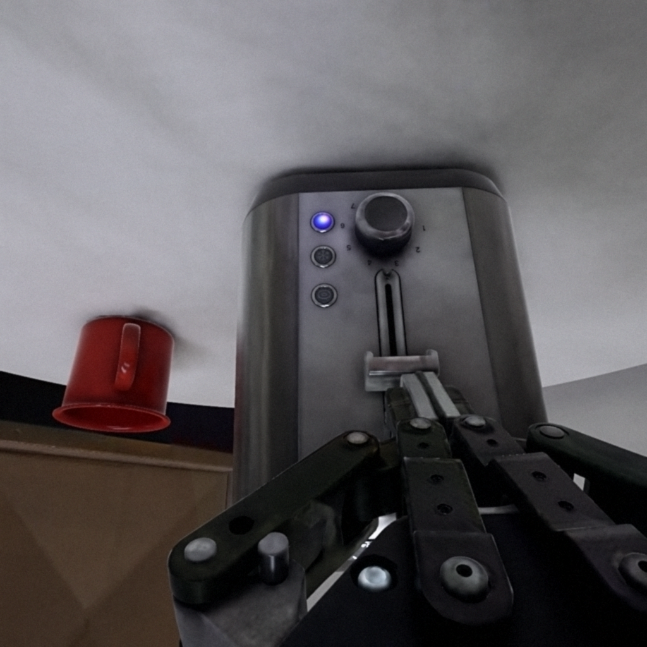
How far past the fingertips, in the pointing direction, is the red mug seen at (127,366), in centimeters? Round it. Approx. 17 cm
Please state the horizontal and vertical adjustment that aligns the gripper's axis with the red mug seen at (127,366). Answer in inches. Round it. 7 in to the left; 2 in down
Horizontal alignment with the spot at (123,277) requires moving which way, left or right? Left
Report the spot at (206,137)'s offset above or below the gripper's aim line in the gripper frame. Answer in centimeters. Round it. 10 cm up
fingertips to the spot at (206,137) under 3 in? No
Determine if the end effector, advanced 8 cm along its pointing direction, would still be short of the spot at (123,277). Yes
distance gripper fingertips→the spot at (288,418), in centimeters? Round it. Approx. 5 cm
